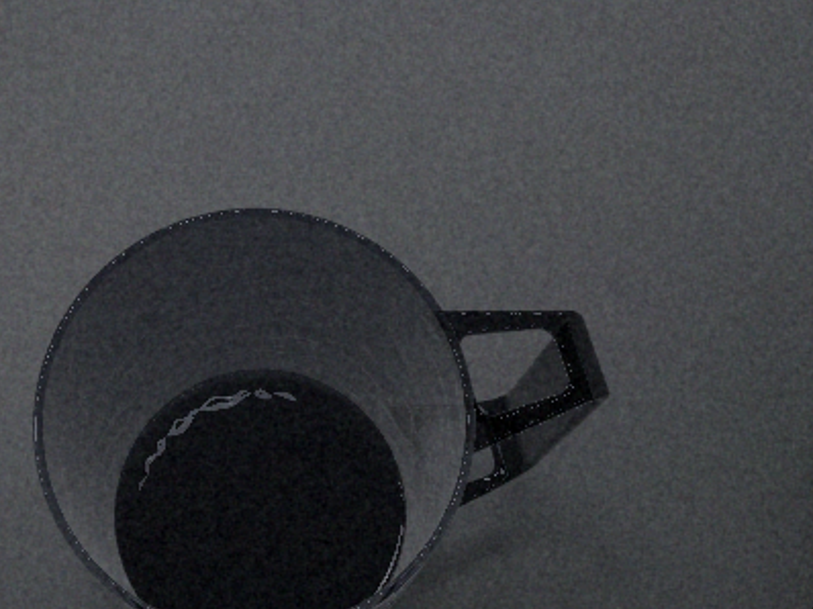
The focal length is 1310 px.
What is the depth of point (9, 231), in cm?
34.6
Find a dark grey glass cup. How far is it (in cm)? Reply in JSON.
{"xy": [217, 440], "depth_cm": 31.9}
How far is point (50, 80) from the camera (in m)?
0.36
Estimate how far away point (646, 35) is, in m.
0.37
